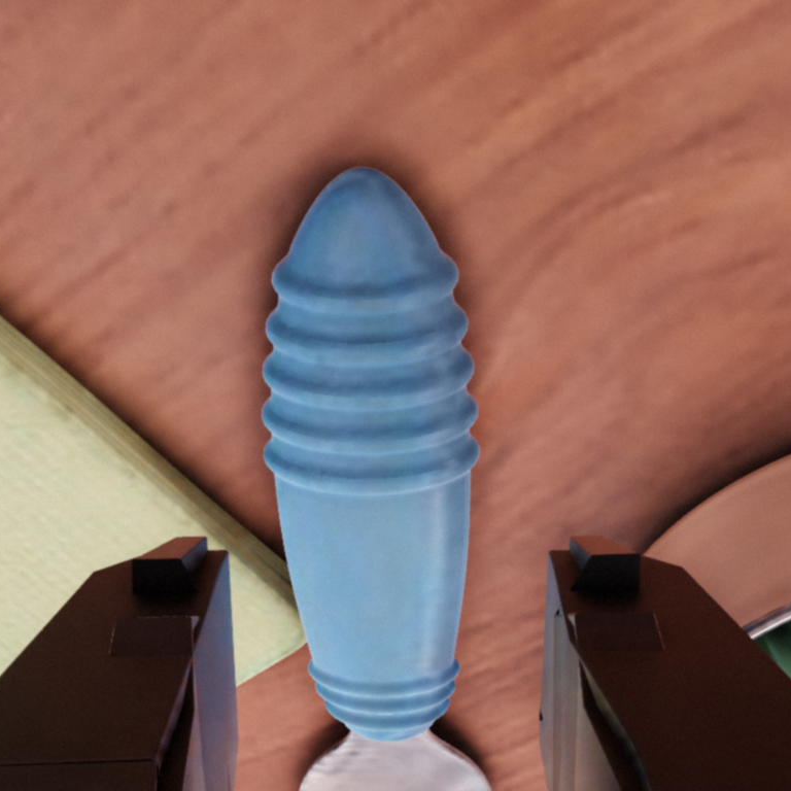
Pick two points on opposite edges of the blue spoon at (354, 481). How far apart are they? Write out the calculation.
Real span ≈ 2.2 cm
Edge pixels: (276, 486), (470, 476)
Apparent span = √((470 - 276)² + (486 - 476)²) = 194 px
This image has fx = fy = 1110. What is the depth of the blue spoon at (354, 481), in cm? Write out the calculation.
Depth = focal length × real span / apparent span = 1110 × 2.2 / 194 = 12.6 cm
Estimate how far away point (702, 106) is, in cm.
11.5
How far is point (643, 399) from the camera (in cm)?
13.7
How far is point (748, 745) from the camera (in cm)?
7.2
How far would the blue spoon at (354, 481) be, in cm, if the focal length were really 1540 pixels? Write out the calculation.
Depth = focal length × real span / apparent span = 1540 × 2.2 / 194 = 17.5 cm
